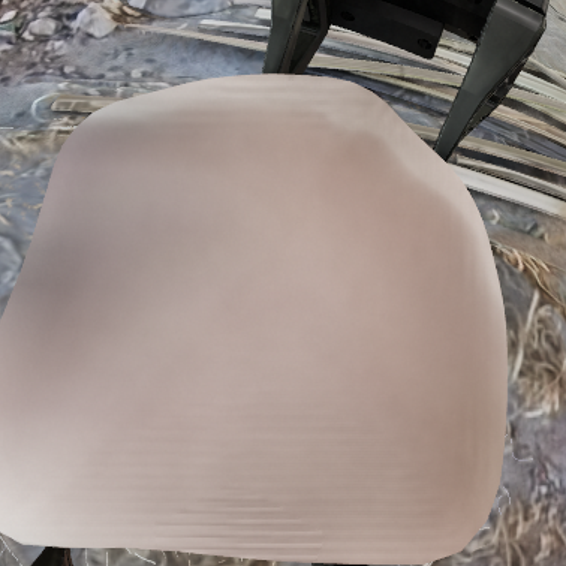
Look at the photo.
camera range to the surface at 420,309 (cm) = 10.0
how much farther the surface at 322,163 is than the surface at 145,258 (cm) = 3.1
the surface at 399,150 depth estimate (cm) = 14.0
